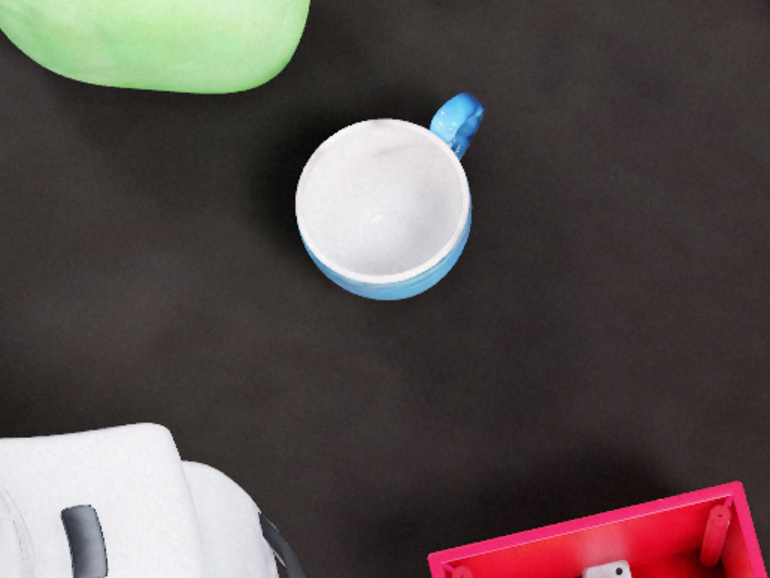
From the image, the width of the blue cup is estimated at sixty millimetres.
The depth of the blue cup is eight hundred eighty-one millimetres.
